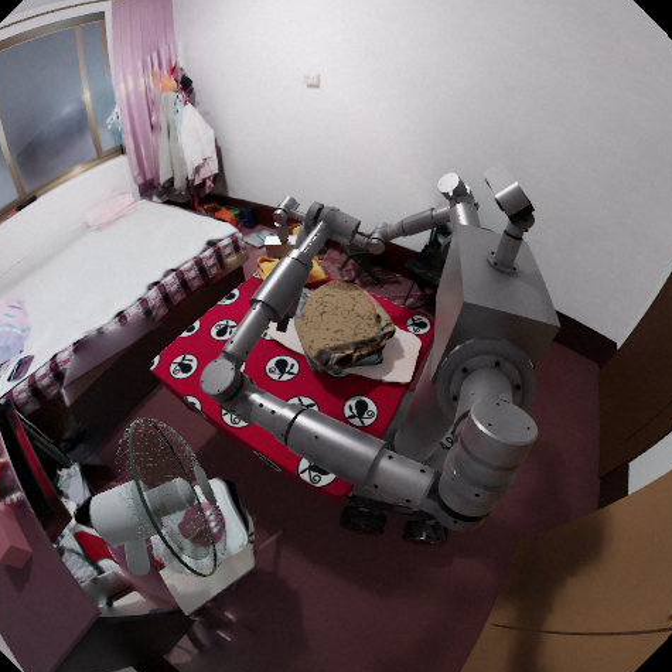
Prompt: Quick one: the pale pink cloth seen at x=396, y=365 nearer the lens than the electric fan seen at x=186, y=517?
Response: nope

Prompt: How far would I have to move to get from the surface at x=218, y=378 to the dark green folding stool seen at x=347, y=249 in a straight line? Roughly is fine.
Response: 179 centimeters

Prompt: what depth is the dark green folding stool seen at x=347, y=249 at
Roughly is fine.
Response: 206 centimeters

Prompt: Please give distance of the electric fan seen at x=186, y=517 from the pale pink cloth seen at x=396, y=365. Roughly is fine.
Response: 79 centimeters

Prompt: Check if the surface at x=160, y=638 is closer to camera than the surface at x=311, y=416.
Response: nope

